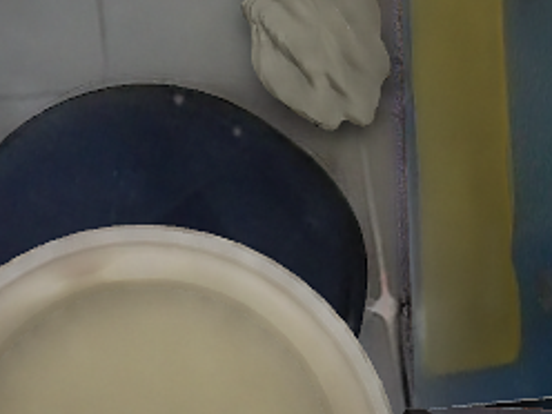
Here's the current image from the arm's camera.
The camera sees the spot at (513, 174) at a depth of 22.5 cm.
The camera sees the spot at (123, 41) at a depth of 33.9 cm.
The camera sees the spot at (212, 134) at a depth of 29.8 cm.
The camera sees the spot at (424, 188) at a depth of 30.0 cm.
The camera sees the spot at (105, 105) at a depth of 29.7 cm.
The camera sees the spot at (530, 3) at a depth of 21.9 cm.
